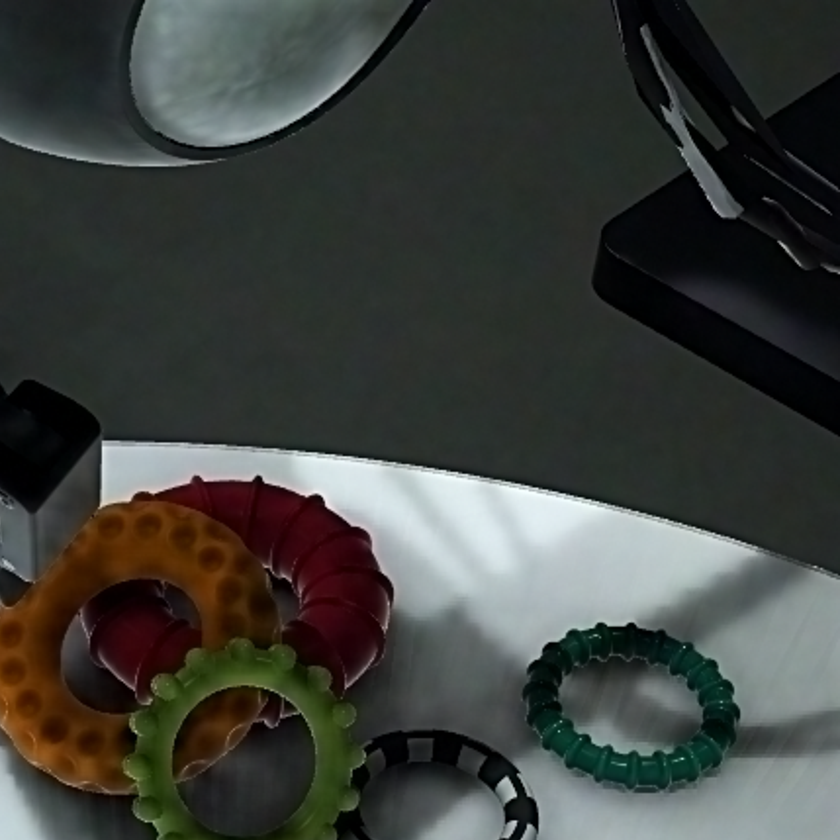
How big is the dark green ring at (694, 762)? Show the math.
Real span ~ 6.1 cm
Edge pixels: (525, 685), (733, 727)
Span in the image = sqrt((733 - 525)**2 + (727 - 685)**2) = 212 px
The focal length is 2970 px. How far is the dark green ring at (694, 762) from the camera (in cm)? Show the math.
Depth = focal length * real span / span in the image = 2970 * 6.1 / 212 = 85.5 cm
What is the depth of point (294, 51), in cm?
50.6
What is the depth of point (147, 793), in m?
0.821
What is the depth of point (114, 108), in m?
0.502
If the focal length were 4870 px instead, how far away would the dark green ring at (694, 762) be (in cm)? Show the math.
Depth = focal length * real span / span in the image = 4870 * 6.1 / 212 = 140.1 cm
